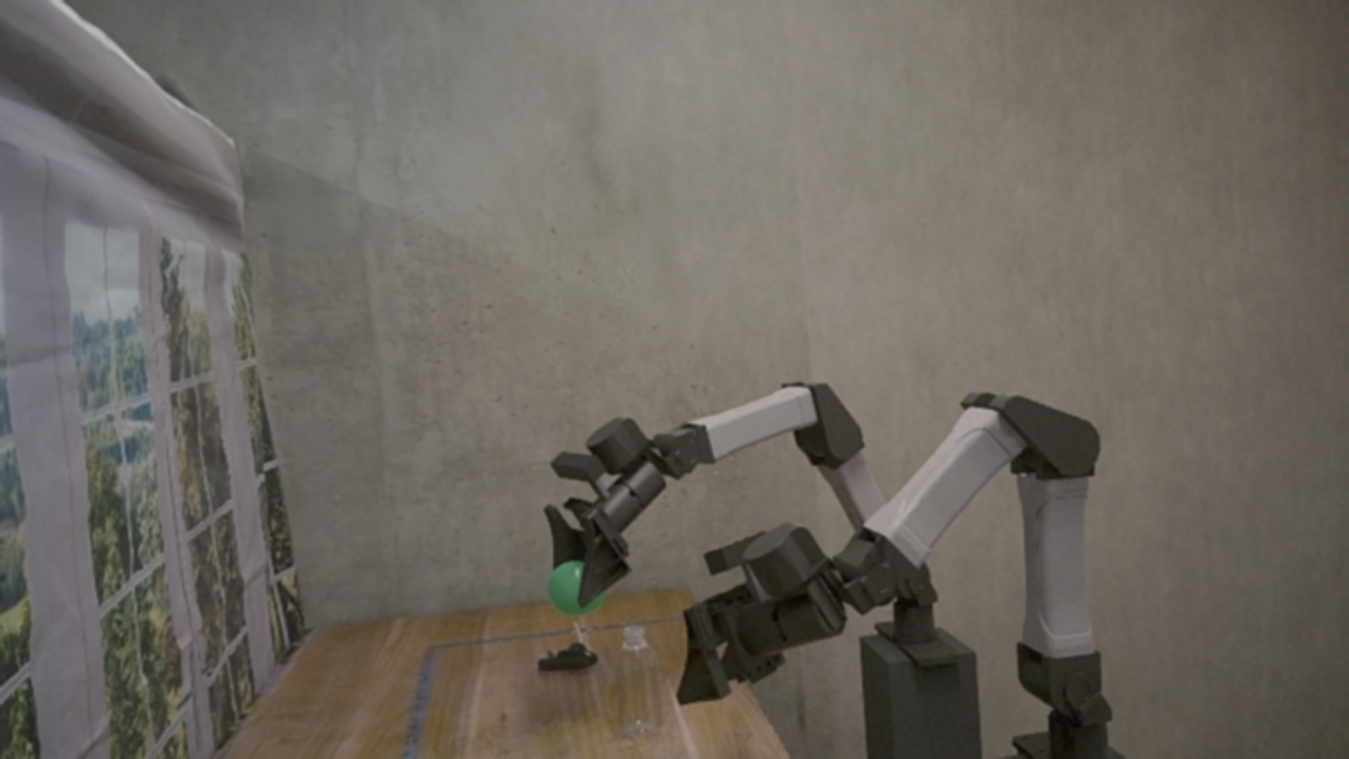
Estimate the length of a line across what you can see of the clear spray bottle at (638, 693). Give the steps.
Real span ≈ 14.2 cm
Edge pixels: (638, 625), (638, 736)
Span in the image = 736 - 625 = 111 px
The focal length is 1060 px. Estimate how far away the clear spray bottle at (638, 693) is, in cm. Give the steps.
Distance from the camera = focal length × real span / span in the image = 1060 × 14.2 / 111 = 135.6 cm
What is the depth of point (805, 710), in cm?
218.3
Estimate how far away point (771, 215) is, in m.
2.148
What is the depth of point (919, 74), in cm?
217.7
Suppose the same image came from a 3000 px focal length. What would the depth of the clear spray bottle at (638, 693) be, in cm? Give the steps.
Distance from the camera = focal length × real span / span in the image = 3000 × 14.2 / 111 = 383.8 cm
